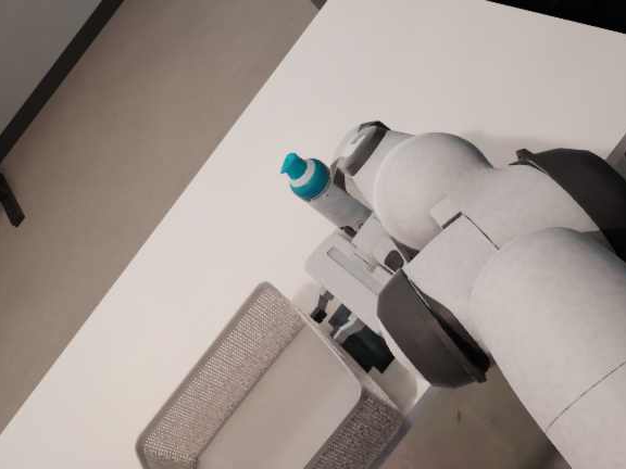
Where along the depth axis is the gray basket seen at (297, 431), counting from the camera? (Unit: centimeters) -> 116 cm
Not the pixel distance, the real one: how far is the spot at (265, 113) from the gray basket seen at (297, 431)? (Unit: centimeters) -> 71 cm
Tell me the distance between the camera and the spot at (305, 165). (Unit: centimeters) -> 116 cm
